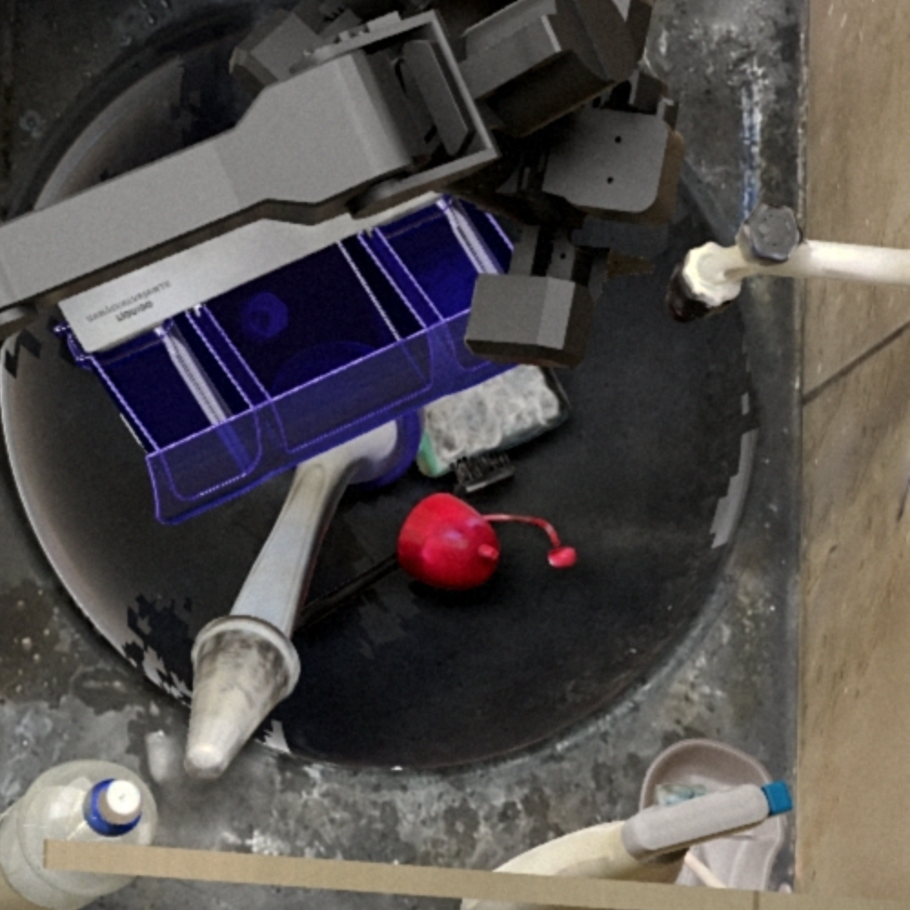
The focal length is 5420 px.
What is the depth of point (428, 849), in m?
2.961
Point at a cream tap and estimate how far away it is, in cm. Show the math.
Location: (694, 299)
Opposite edges: (667, 287), (901, 249)
Size in pixels = sqrt((901 - 667)**2 + (287 - 249)**2) = 237 px
Real size ~ 12.0 cm
Distance from the camera = focal length * real size / size in pixels = 5420 * 12.0 / 237 = 274.4 cm
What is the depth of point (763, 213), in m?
2.704
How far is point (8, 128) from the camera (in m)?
2.992
